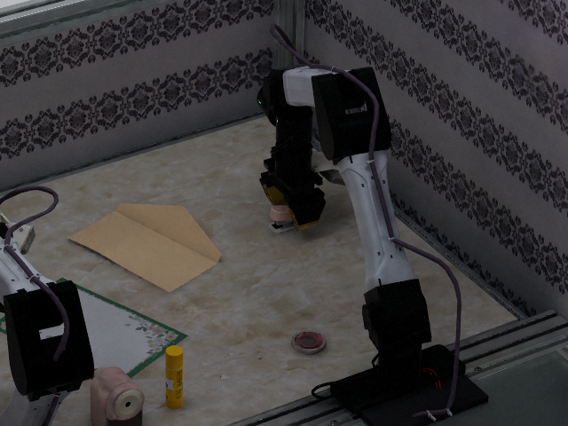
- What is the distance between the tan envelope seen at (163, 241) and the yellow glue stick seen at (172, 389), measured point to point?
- 0.43 m
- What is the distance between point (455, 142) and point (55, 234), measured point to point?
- 0.65 m
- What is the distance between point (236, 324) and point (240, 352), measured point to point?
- 0.07 m
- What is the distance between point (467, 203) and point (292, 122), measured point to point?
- 0.32 m
